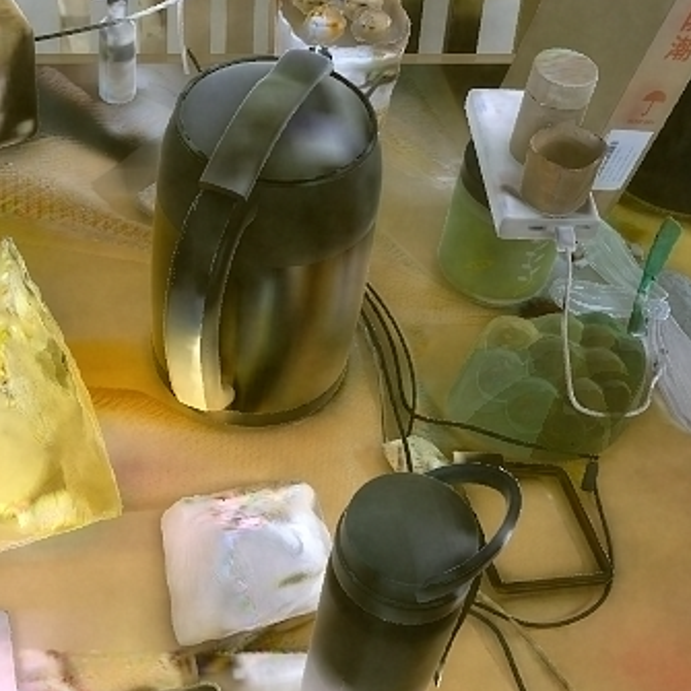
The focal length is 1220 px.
The surface at column 531, row 246 — depth?
[A] 963 millimetres [B] 1854 millimetres [C] 3570 millimetres
[A]
When you look at this picture and think about how far things are from the camera, which would you say is nearer, the surface at column 648, row 201 or the electric kettle at column 291, row 161?
[A] the surface at column 648, row 201 [B] the electric kettle at column 291, row 161
[B]
The surface at column 227, row 153 or the small brown container at column 560, row 188: which one is farther away from the camera?
[A] the surface at column 227, row 153 [B] the small brown container at column 560, row 188
[B]
Check: the surface at column 71, row 399 nearer than 1000 millimetres to camera?
[A] No [B] Yes
[B]
Is the surface at column 593, row 38 or the surface at column 265, row 75 the nearer one?
[A] the surface at column 265, row 75 [B] the surface at column 593, row 38
[A]
